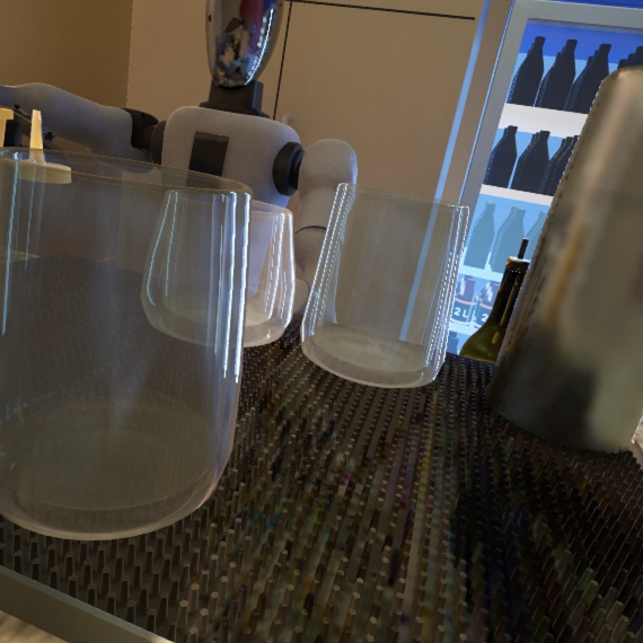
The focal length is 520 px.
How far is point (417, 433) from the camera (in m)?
0.275
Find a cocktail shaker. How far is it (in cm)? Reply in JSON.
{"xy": [609, 316], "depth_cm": 24.8}
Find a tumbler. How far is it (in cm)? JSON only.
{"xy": [123, 245], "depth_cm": 12.5}
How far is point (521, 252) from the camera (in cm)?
56.7
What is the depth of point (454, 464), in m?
0.252
